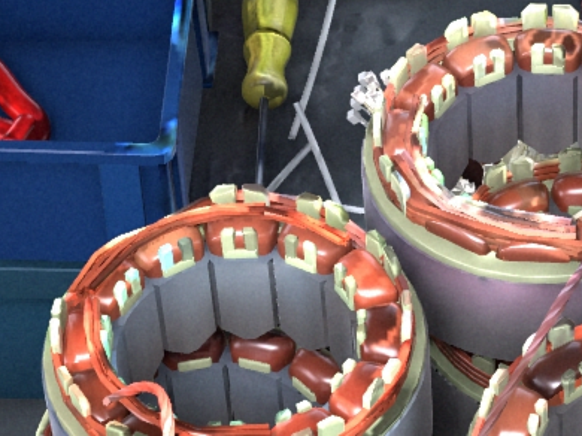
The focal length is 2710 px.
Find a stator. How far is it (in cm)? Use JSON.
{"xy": [93, 372], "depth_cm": 82.5}
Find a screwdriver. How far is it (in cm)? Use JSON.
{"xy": [264, 91], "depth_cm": 130.4}
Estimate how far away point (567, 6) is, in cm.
92.4
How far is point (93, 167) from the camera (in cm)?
108.3
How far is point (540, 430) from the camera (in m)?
0.81
